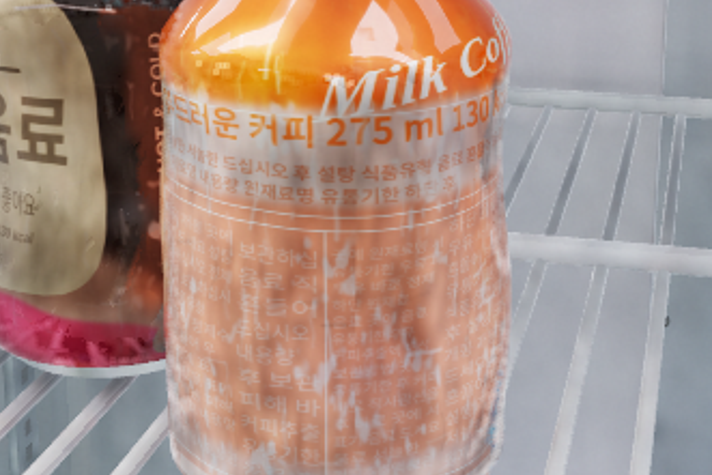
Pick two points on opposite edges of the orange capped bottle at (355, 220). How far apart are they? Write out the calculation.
Actual size ≈ 6.1 cm
Edges: (161, 220), (505, 220)
Size in the image = 505 − 161 = 344 px
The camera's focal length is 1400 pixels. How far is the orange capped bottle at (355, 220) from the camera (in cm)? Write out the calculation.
Distance = focal length × actual size / size in the image = 1400 × 6.1 / 344 = 24.8 cm
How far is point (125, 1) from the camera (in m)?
0.288
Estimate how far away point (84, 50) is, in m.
0.289
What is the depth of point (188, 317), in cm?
24.5
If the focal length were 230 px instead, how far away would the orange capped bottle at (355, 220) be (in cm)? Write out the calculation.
Distance = focal length × actual size / size in the image = 230 × 6.1 / 344 = 4.1 cm
